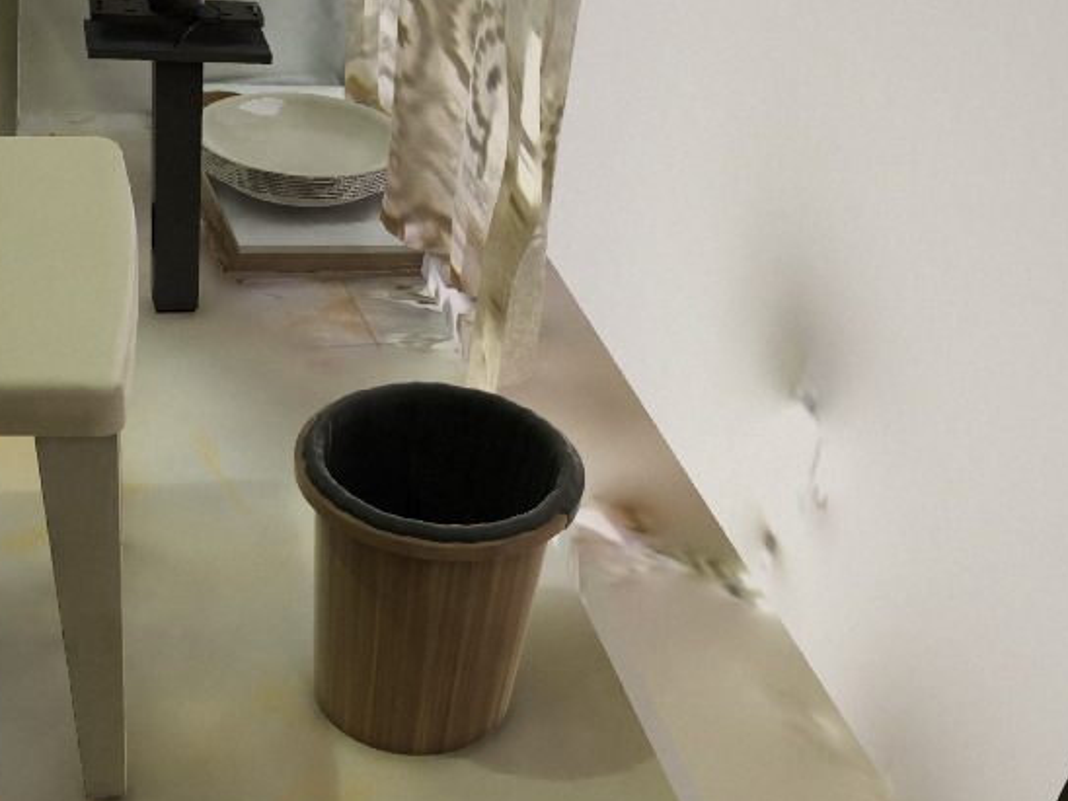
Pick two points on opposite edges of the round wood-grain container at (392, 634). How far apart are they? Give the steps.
Real span: about 33.1 cm
Edges: (432, 382), (462, 748)
Span in the image = sqrt((462 - 432)^2 + (748 - 382)^2) = 367 px
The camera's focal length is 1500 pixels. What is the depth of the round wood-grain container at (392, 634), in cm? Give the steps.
Distance = focal length * real span / span in the image = 1500 * 33.1 / 367 = 135.3 cm
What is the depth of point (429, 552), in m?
1.180
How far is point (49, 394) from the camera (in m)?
0.994
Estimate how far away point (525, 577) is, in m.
1.272
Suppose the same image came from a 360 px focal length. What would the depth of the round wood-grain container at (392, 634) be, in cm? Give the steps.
Distance = focal length * real span / span in the image = 360 * 33.1 / 367 = 32.5 cm
